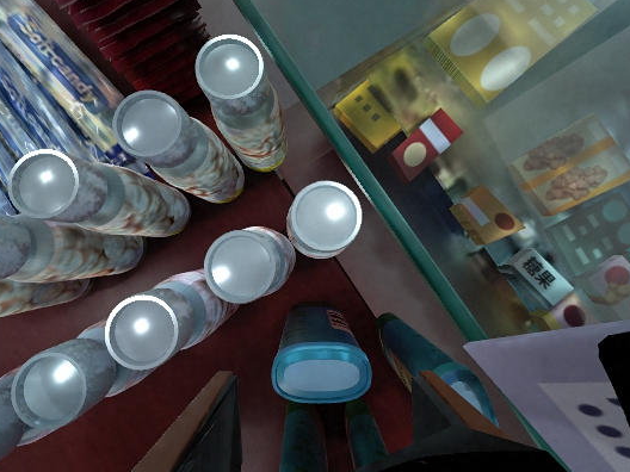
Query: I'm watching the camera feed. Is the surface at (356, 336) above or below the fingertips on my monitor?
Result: above
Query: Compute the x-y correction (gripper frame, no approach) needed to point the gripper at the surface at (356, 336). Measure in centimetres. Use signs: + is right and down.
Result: (3.1, 1.5)
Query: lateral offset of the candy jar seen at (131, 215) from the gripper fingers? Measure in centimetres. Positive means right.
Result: -9.5
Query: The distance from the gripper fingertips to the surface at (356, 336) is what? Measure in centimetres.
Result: 10.6
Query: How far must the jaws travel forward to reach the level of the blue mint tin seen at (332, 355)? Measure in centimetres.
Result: 2.3
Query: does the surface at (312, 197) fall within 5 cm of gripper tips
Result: no
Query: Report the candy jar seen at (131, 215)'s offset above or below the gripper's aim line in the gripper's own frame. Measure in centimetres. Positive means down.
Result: -6.7
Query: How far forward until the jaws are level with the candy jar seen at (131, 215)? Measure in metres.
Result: 0.042
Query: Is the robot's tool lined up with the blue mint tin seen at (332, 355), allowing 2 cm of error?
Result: yes
